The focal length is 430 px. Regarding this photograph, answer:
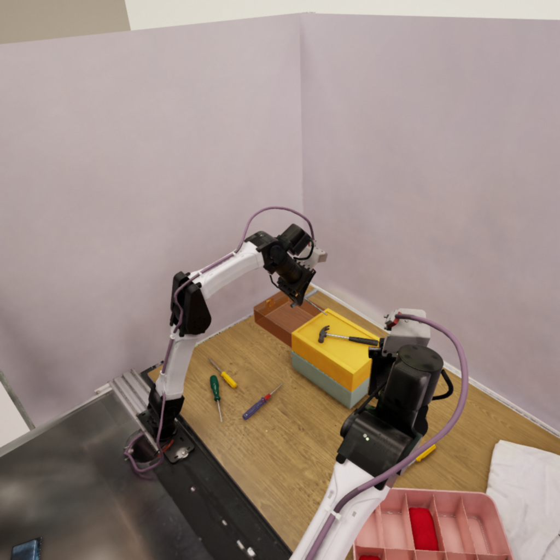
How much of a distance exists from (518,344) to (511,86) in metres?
0.646

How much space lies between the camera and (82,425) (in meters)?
1.206

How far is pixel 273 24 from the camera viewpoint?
3.954 feet

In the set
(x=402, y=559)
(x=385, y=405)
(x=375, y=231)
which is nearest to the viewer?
(x=385, y=405)

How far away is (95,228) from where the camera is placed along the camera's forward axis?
1110 mm

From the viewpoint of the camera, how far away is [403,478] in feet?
3.435

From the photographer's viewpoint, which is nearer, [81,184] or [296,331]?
[81,184]

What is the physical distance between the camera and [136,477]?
1.072 metres

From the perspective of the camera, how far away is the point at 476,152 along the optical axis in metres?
1.021

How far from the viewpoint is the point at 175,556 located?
920 millimetres

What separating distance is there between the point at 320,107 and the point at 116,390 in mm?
1073

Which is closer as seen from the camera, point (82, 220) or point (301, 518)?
point (301, 518)

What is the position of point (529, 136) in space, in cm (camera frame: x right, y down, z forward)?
(53.5, -30.6, 91.9)

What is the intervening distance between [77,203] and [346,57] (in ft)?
2.671

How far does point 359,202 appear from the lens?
1372mm

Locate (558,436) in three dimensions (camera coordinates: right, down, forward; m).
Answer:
(0.742, 0.417, 1.145)

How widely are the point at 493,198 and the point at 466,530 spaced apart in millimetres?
744
